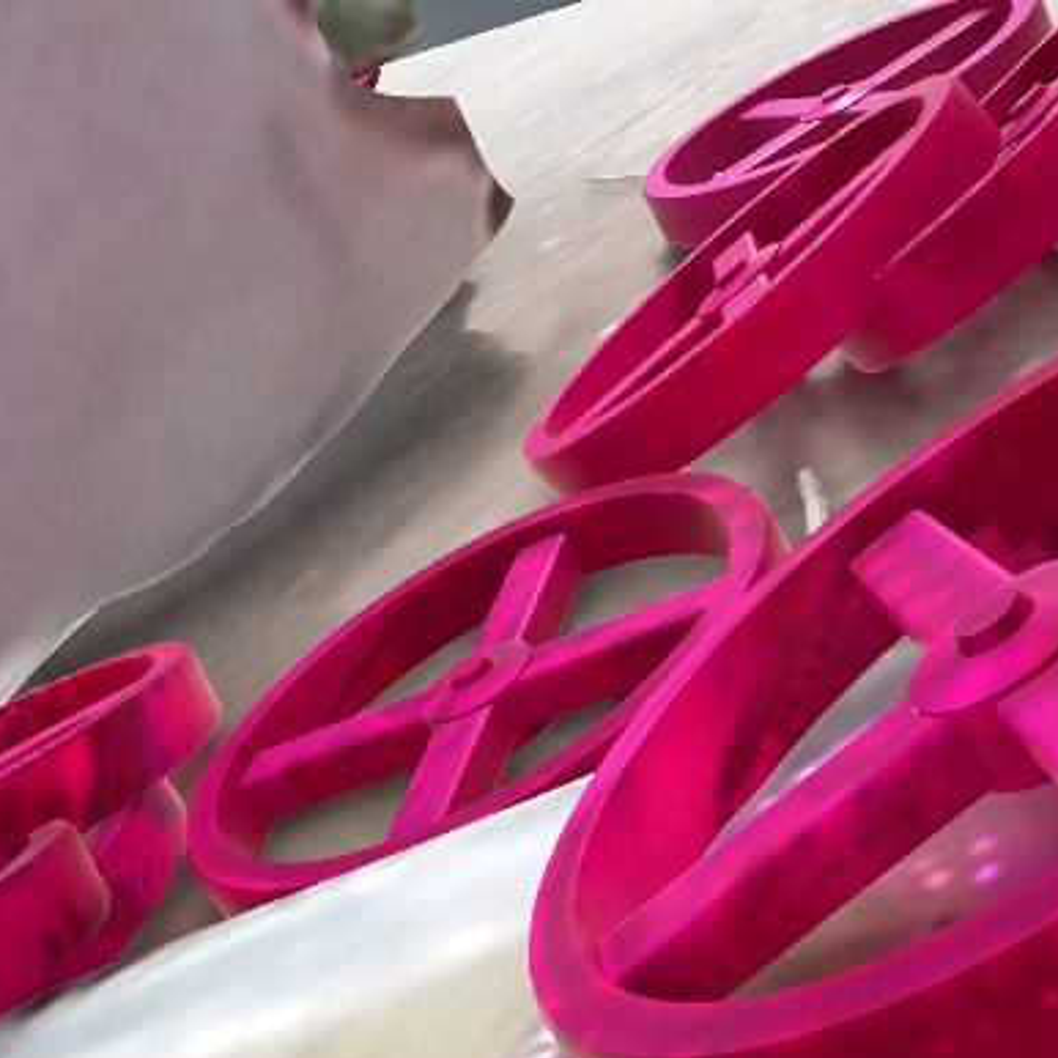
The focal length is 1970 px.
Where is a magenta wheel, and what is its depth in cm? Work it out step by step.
Position in the image: (766, 278)
Edge pixels: (551, 491), (980, 105)
Apparent size = sqrt((980 - 551)^2 + (491 - 105)^2) = 577 px
True size ≈ 6.1 cm
Depth = focal length * true size / apparent size = 1970 * 6.1 / 577 = 20.8 cm
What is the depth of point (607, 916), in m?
0.116
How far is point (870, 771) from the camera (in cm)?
10.4
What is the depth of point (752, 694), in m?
0.132
